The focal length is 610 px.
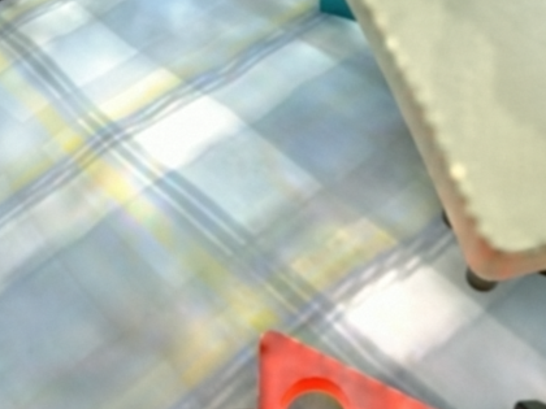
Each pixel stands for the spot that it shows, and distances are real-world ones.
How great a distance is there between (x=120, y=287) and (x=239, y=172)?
0.048 m

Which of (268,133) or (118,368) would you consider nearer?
(118,368)

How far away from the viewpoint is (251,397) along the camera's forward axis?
0.455ft

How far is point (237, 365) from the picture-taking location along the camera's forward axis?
0.143 metres

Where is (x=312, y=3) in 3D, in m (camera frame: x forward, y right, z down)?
(0.225, 0.014, -0.077)

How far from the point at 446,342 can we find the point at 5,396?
114mm

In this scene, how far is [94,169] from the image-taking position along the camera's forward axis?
185 millimetres

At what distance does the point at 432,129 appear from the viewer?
12.0 centimetres

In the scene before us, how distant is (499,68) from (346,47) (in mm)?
86

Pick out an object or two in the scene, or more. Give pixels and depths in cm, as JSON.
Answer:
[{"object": "red triangle", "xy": [371, 403], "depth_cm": 10.5}]

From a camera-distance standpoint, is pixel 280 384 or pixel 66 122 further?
pixel 66 122

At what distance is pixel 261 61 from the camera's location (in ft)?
0.680

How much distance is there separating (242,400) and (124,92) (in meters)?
0.117

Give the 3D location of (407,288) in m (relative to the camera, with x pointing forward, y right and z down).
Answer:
(0.152, 0.034, 0.021)

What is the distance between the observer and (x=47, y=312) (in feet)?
0.518

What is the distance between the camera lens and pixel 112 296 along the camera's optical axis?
159 mm

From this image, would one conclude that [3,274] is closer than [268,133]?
Yes

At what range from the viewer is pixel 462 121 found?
121 millimetres
